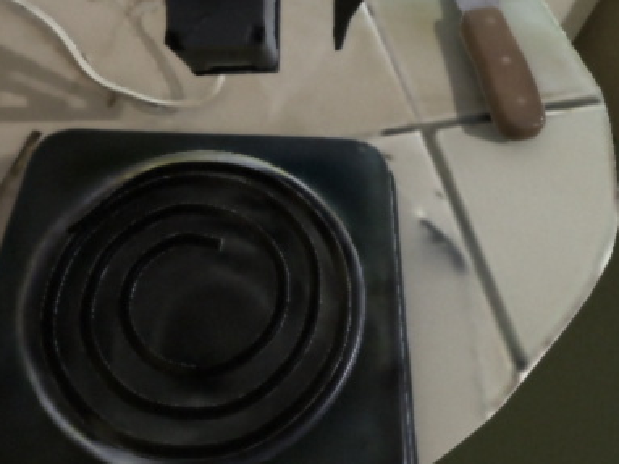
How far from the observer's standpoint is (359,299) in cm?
24.7

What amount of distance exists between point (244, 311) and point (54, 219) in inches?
4.56

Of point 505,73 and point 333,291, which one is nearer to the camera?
point 333,291

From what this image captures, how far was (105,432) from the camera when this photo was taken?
204mm

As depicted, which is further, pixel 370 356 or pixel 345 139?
pixel 345 139

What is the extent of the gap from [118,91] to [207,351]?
8.54 inches

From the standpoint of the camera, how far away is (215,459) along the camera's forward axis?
0.696 feet

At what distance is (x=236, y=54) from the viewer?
4.94 inches

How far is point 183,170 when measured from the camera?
10.53 inches

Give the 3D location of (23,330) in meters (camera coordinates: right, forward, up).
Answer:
(-0.135, 0.230, -0.047)

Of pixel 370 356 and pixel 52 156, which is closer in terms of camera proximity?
pixel 370 356

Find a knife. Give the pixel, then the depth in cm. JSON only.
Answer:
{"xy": [506, 65], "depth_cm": 36.8}

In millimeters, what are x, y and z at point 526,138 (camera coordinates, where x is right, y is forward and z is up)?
(143, 352, 62)

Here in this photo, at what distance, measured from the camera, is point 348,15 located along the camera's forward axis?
217 millimetres

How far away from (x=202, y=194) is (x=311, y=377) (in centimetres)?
11.2

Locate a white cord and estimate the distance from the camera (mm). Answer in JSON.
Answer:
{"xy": [65, 42], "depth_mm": 372}

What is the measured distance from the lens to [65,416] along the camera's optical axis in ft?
0.704

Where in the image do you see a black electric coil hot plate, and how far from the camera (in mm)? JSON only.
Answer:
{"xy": [189, 374], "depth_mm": 217}

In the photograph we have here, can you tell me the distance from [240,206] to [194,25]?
154 millimetres

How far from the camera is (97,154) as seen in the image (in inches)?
11.07
